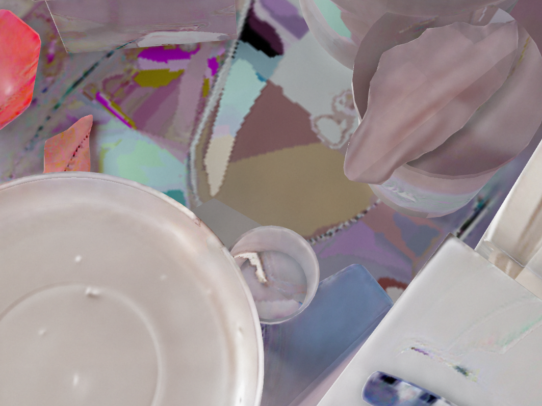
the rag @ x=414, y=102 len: 0.2 m
